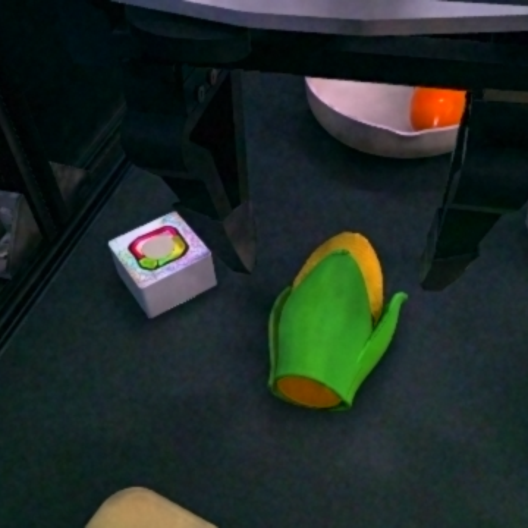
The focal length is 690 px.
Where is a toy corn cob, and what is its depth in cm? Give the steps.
Position in the image: (330, 343)
Edge pixels: (284, 400), (362, 274)
Size in the image = √((362 − 284)² + (400 − 274)²) = 148 px
True size ≈ 6.0 cm
Depth = focal length × true size / size in the image = 690 × 6.0 / 148 = 28.0 cm
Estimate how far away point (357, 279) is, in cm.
27.2
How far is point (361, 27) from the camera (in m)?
0.158
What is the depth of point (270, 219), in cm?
36.4
